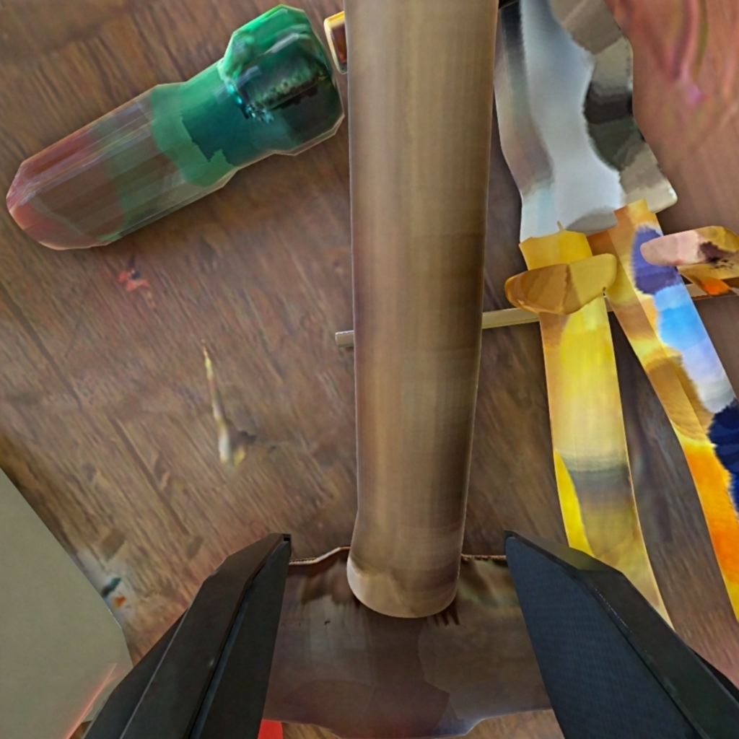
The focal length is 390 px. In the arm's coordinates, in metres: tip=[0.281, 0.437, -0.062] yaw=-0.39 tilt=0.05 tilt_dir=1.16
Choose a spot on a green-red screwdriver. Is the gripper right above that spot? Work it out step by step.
Green-red screwdriver: pixel (81, 175)
Spot straight below the gripper: (396, 498)
Error right in the image ≈ -0.071 m
Error up in the image ≈ 0.084 m
Image right, in the arm's axes = (cos(yaw), sin(yaw)) = (cos(-0.39), sin(-0.39)) = (0.925, -0.380)
Image up, in the arm's axes = (-sin(yaw), cos(yaw)) = (0.380, 0.925)
Move = error right × image right + error up × image up = -0.071 × (0.925, -0.380) + 0.084 × (0.380, 0.925) = (-0.034, 0.105) m
Target = tip + move = (0.281, 0.437) + (-0.034, 0.105) = (0.247, 0.542) m
Distance to move = √((-0.034)² + 0.105²) = 0.110 m
Lined up (within 0.02 m)? 0.110 ≥ 0.02, so no
